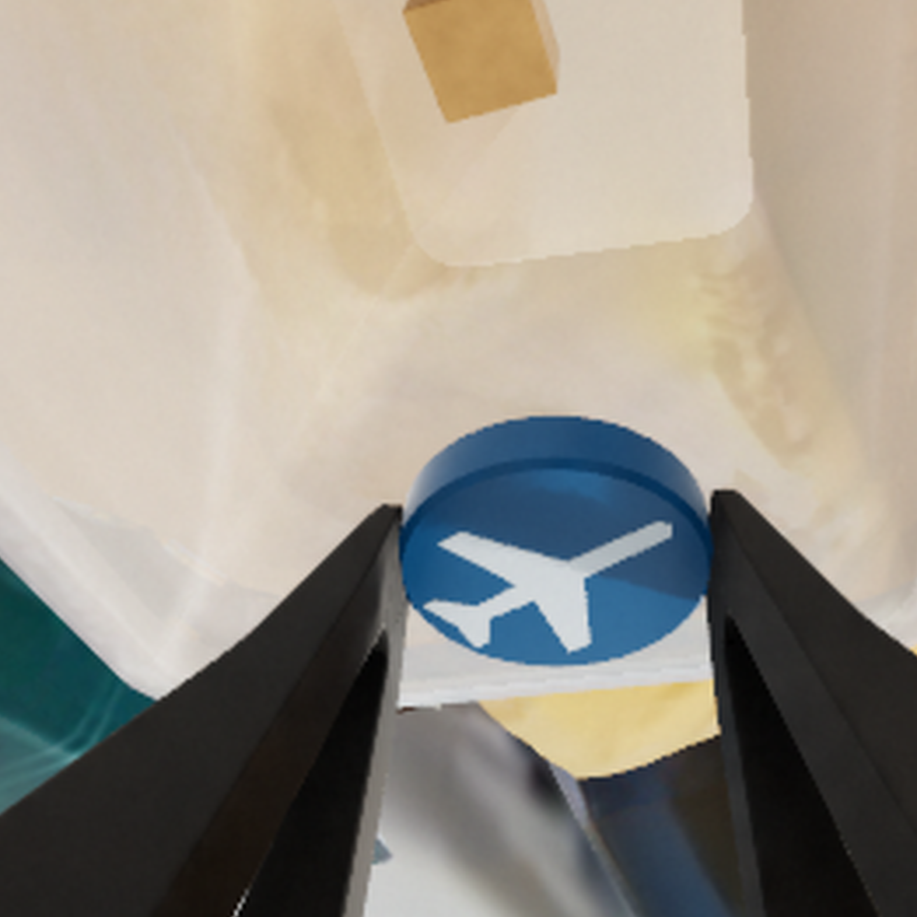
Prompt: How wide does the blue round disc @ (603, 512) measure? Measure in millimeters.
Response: 37 mm.

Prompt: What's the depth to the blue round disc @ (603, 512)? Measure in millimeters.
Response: 102 mm.

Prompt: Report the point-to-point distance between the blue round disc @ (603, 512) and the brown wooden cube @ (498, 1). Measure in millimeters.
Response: 142 mm.

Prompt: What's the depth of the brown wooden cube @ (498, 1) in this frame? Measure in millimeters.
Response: 203 mm.

